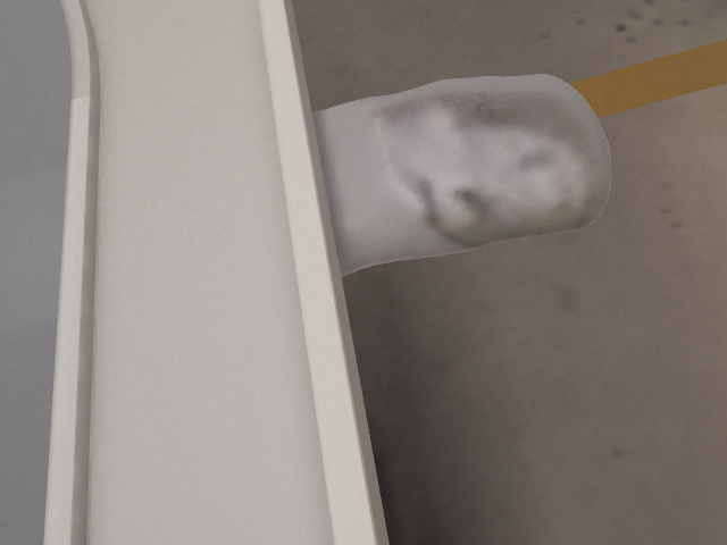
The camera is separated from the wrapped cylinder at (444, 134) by 11 inches.
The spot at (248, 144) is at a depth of 12 inches.
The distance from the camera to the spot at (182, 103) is 12 inches.
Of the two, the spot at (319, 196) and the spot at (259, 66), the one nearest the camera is the spot at (319, 196).
